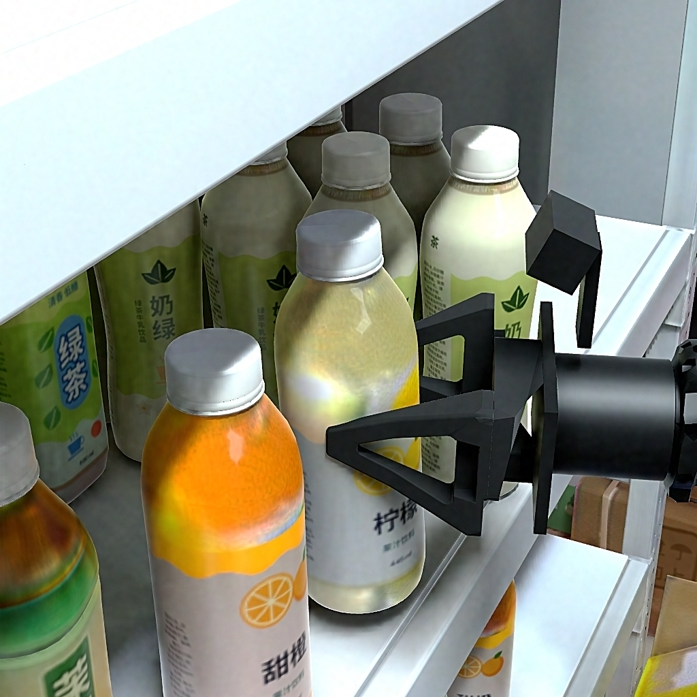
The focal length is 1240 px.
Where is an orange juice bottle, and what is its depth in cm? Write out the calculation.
Position in the image: (212, 510)
Edges: (144, 517), (304, 510)
Size in the image = sqrt((304 - 144)^2 + (517 - 510)^2) = 160 px
Physical size: about 6.5 cm
Depth = focal length * physical size / size in the image = 1240 * 6.5 / 160 = 50.4 cm
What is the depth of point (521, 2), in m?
2.090
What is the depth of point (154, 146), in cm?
31.3
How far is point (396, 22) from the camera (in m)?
0.430
